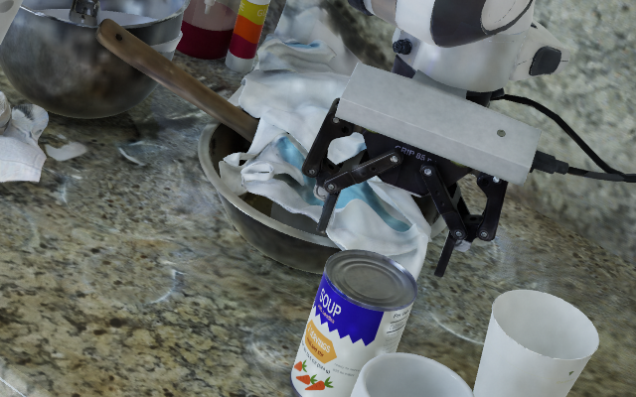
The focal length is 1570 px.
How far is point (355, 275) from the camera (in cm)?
122.2
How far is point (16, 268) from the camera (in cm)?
129.8
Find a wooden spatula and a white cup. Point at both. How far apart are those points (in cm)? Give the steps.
Wooden spatula: at (229, 116), depth ~ 143.6 cm
White cup: at (548, 342), depth ~ 127.6 cm
Gap across the image ~ 32.9 cm
Depth gap = 143.6 - 127.6 = 16.0 cm
Total distance = sqrt(gap across the image**2 + depth gap**2) = sqrt(32.9**2 + 16.0**2) = 36.6 cm
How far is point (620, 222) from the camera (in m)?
1.55
